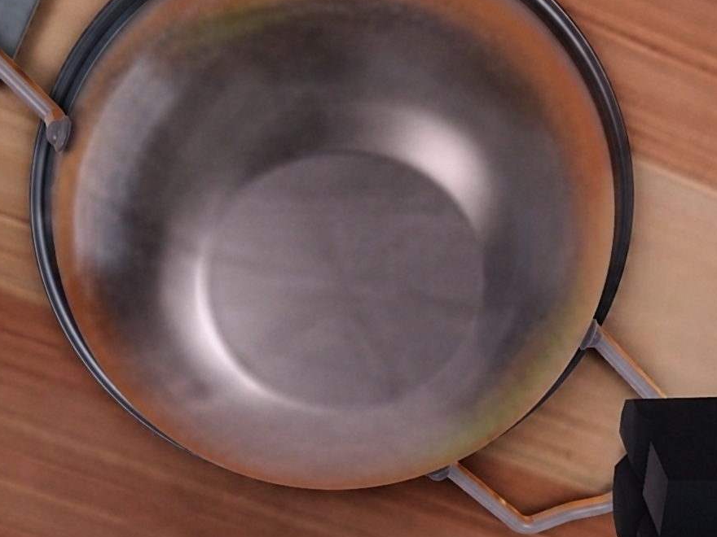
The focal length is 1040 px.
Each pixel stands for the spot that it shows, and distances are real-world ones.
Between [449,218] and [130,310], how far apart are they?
0.153ft

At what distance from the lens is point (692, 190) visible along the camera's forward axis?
174 millimetres

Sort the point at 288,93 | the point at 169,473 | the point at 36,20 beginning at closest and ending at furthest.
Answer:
the point at 288,93
the point at 36,20
the point at 169,473

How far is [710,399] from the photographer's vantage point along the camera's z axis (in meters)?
0.107

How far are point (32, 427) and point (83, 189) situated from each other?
0.056m

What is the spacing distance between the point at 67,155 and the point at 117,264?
0.065 ft

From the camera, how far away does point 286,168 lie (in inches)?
5.40

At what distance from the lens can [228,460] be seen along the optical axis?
0.161 metres

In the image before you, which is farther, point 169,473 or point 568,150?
point 169,473

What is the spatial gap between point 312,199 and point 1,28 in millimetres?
59

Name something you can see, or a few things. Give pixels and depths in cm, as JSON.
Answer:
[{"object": "round metal container", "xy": [342, 154], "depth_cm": 13.7}]

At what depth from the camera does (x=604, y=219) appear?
0.510 feet

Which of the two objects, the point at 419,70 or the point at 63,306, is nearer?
the point at 419,70

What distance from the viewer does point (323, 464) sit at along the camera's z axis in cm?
15.7

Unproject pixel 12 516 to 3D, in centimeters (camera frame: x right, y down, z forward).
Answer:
(-6.3, 4.5, 18.9)

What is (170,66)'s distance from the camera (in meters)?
0.141

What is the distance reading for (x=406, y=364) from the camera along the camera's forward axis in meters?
0.147

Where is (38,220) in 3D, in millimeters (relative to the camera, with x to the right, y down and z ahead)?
(-52, -8, 168)
